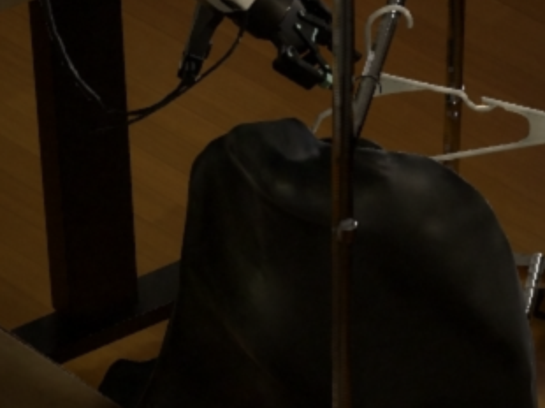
What's the z-distance of the clothes rack seen at (343, 138) from the camera?
A: 14 feet
B: 29 feet
C: 6 feet
D: 3 feet
A
What's the straight distance from the surface at (71, 145) over to the surface at (412, 72)?
A: 3 feet
B: 7 feet
C: 1 foot
D: 14 feet
A
Can you measure the surface at (289, 41) to the clothes rack seen at (343, 138)? A rough figure will do.
1 foot.
